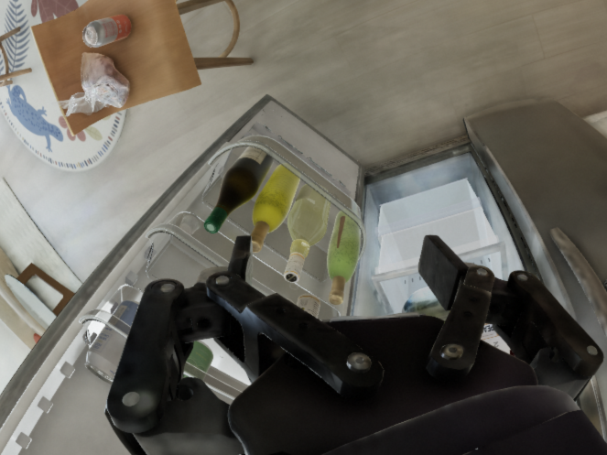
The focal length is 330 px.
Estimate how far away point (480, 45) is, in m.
0.975
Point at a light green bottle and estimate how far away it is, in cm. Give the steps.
Location: (351, 232)
Opposite edges: (327, 256), (357, 261)
Size in pixels = sqrt((357 - 327)^2 + (261 - 256)^2) = 30 px
Real size ≈ 6.3 cm
Distance = focal length * real size / size in pixels = 330 * 6.3 / 30 = 69.3 cm
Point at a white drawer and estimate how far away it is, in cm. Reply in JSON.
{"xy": [475, 232], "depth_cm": 89.2}
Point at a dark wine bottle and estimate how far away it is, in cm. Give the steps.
Location: (244, 173)
Opposite edges: (221, 182), (248, 200)
Size in pixels = sqrt((248 - 221)^2 + (200 - 182)^2) = 32 px
Real size ≈ 6.3 cm
Distance = focal length * real size / size in pixels = 330 * 6.3 / 32 = 65.0 cm
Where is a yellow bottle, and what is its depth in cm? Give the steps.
Location: (276, 189)
Opposite edges: (255, 200), (284, 219)
Size in pixels = sqrt((284 - 255)^2 + (219 - 200)^2) = 35 px
Real size ≈ 6.7 cm
Distance = focal length * real size / size in pixels = 330 * 6.7 / 35 = 63.2 cm
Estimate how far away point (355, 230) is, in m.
0.717
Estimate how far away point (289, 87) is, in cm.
128.3
